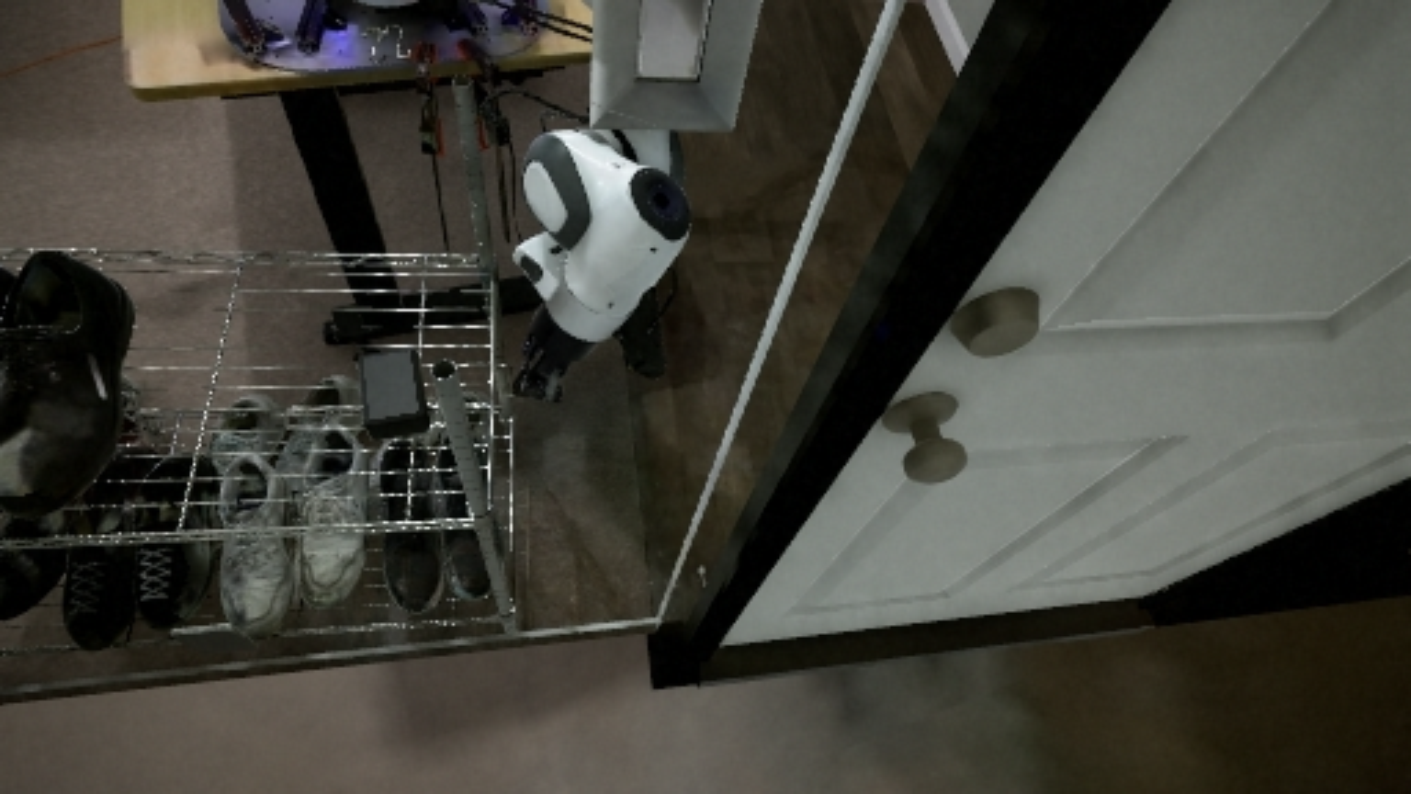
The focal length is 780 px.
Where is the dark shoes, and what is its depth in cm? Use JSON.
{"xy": [423, 588], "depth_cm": 124.6}
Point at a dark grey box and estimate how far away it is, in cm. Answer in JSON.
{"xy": [389, 379], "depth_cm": 95.2}
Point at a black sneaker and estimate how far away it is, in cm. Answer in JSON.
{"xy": [78, 351], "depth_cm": 88.3}
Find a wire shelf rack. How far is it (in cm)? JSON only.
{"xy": [458, 434], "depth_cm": 75.0}
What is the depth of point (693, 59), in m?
0.399
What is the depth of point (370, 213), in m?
1.363
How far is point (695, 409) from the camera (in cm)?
172.8
